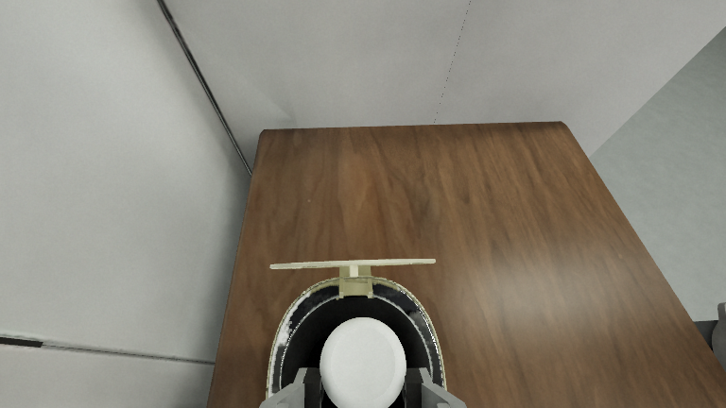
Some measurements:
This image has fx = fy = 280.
Operator: Work out how far point (x=253, y=244) is from point (x=300, y=255). [millimetres] Number only.
Robot: 70
Operator: Which one is more in the foreground, point (x=455, y=280) or point (x=320, y=318)?
Robot: point (x=320, y=318)
Operator: between point (x=285, y=384) and point (x=224, y=152) which is further from camera
Robot: point (x=224, y=152)
Operator: In this picture, how far from the camera is point (x=253, y=244)? [millimetres] Number only.
Robot: 401
Operator: Not the pixel distance, the real one: how far is point (x=455, y=280) from point (x=224, y=152)? [millimetres] Number only.
Robot: 450
Operator: Please report how much more distance separates the camera from point (x=632, y=183) than from point (x=300, y=255). [millimetres] Number only.
Robot: 1027
